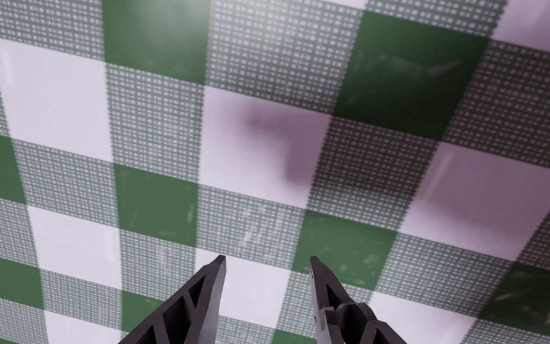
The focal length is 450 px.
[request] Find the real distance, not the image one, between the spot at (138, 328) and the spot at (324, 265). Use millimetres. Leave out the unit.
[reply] 41
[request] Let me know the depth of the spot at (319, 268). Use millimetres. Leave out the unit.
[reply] 99
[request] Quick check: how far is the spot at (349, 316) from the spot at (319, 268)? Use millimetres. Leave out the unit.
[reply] 13
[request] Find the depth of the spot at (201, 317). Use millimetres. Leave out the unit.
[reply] 83
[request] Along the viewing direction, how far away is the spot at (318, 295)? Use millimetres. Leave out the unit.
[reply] 94
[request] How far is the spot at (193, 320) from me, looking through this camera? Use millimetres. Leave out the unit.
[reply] 82
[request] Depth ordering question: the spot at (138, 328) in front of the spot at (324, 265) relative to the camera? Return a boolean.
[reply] True
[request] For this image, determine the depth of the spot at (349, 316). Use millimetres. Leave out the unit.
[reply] 89
